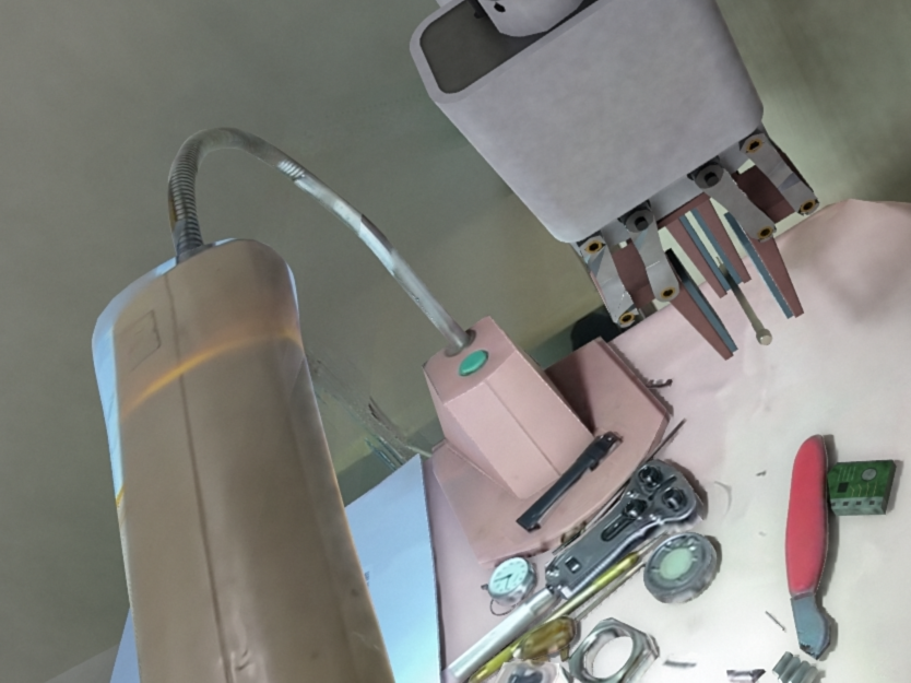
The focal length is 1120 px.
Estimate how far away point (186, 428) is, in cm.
31.6
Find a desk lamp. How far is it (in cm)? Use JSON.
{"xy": [232, 560], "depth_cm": 27.1}
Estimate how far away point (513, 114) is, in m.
0.330
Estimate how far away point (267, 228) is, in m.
1.130
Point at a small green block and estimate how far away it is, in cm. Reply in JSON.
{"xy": [858, 485], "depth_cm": 45.6}
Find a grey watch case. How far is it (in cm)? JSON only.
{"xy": [682, 573], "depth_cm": 47.1}
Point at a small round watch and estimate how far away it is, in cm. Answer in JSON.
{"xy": [500, 585], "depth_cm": 53.0}
